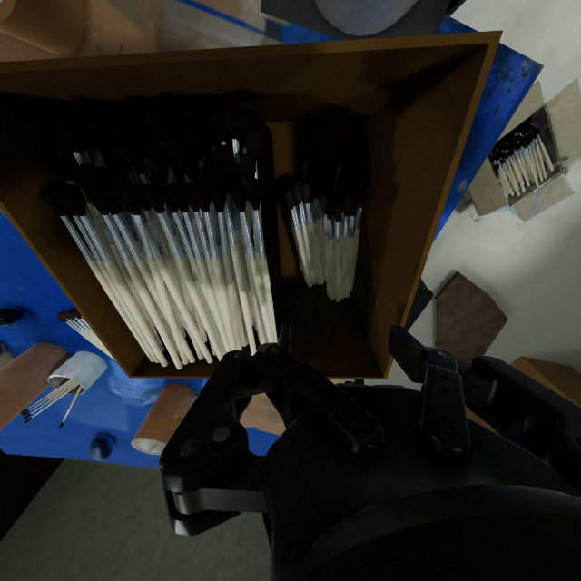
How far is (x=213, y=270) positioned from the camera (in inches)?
7.19

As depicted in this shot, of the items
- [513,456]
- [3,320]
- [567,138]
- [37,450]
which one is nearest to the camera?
[513,456]

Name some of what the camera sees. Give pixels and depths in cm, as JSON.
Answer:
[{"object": "brushes", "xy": [220, 245], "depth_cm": 17.9}]

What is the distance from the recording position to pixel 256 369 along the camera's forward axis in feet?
0.341

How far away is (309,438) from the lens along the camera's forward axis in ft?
0.211

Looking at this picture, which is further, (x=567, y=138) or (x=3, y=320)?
(x=567, y=138)

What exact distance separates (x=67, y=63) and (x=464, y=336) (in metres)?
1.905

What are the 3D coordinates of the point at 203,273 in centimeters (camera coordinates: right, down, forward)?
(-7.6, -1.5, 18.2)

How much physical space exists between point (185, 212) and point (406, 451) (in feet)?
0.598

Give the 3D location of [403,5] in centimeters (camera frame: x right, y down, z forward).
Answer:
(11.7, -29.5, 21.4)

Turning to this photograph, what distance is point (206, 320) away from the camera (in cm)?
21.5

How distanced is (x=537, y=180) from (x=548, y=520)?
1355 mm

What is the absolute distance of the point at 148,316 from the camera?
22.7cm

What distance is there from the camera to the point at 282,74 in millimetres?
122

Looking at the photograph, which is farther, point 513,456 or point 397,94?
point 397,94

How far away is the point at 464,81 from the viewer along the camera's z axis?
0.110 metres

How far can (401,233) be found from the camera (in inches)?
7.16

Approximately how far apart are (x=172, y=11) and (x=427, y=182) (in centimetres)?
34.1
